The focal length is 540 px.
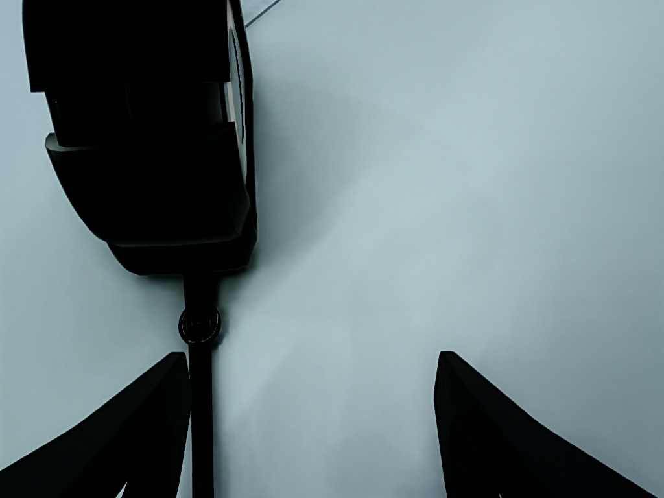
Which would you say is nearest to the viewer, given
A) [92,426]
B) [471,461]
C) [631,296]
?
[92,426]

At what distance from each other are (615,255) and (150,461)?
0.15m

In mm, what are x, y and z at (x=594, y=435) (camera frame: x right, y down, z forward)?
(73, 52, 149)

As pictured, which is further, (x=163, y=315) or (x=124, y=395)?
(x=163, y=315)

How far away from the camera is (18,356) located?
156mm

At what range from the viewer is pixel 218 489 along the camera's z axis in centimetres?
14.0

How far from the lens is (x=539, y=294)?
16.9 cm

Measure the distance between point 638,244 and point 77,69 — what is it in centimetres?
17.2

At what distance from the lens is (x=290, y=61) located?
215 mm

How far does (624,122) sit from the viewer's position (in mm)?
203

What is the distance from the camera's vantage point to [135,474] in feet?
0.33

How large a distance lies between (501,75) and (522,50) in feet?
0.06

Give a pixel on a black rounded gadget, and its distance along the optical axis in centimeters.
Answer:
(106,79), 10.7 centimeters

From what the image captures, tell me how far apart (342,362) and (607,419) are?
0.08m

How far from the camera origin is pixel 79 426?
7.9 centimetres

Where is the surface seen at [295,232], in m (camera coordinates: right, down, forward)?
(-0.012, -0.005, 0.177)

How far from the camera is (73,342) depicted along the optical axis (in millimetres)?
158

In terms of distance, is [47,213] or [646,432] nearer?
[646,432]
